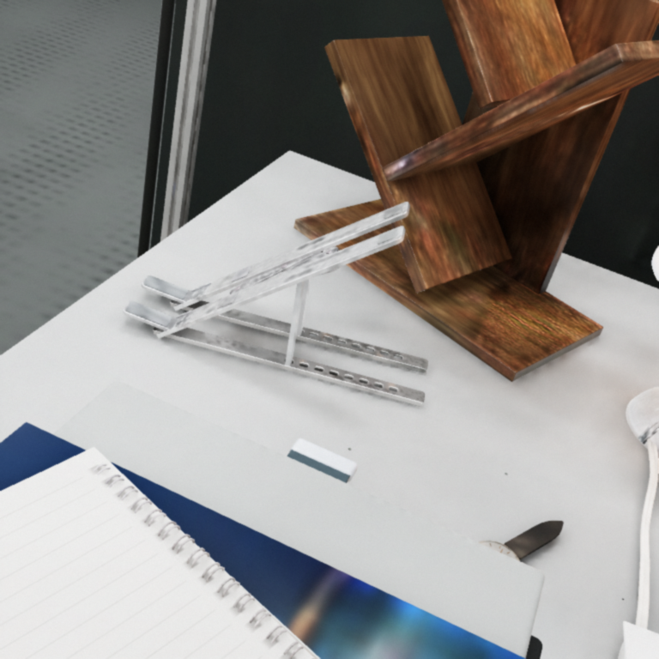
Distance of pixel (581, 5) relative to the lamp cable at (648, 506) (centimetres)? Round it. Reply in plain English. Between the lamp cable at (648, 506) and pixel (581, 5), the distance is 45 centimeters.
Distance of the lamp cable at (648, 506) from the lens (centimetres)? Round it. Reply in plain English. The estimated depth of the lamp cable at (648, 506) from the camera is 64 centimeters.
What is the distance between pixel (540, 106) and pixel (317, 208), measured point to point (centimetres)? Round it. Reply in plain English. The vector from pixel (540, 106) to pixel (317, 208) has a length of 34 centimeters.
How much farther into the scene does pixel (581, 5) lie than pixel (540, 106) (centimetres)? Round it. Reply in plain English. How much farther pixel (581, 5) is than pixel (540, 106) from the camera: 11 centimeters.
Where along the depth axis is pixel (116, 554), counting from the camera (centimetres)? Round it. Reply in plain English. Pixel (116, 554) sits 31 centimeters from the camera.
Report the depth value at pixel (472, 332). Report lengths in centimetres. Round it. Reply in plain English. Seen from the camera, pixel (472, 332) lies at a depth of 78 centimeters.
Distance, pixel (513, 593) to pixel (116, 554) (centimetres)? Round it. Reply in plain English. A straight line from pixel (513, 593) to pixel (116, 554) would be 19 centimeters long.
